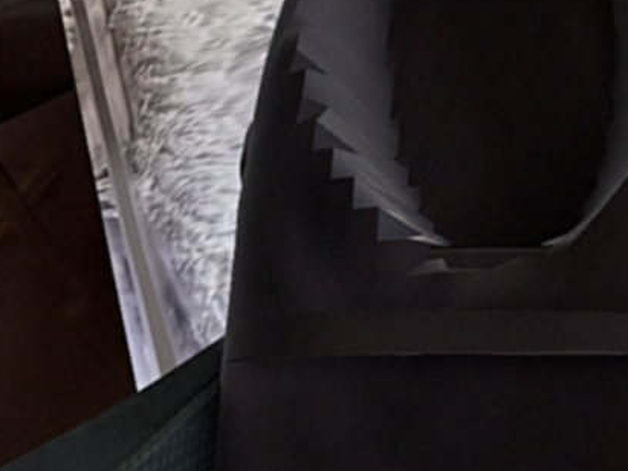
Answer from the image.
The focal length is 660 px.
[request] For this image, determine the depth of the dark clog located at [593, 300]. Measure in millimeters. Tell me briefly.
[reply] Depth: 57 mm.
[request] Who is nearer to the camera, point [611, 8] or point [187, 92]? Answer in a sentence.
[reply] Point [611, 8] is nearer.
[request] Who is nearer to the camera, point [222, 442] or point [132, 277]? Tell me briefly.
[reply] Looks like point [222, 442].
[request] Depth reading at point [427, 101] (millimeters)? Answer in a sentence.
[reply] That's 106 mm.
